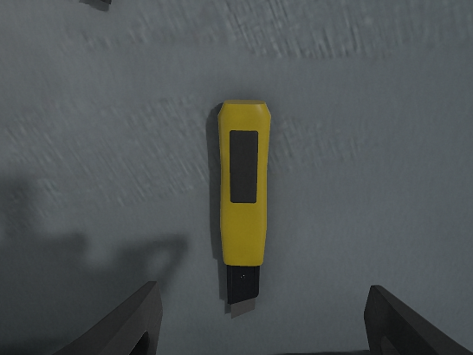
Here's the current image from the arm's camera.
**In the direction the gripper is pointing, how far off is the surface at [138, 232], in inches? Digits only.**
5

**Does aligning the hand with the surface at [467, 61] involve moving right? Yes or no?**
yes

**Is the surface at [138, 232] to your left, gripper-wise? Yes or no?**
yes

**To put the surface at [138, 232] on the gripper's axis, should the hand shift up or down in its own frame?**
down

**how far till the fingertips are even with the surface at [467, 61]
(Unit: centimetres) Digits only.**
12

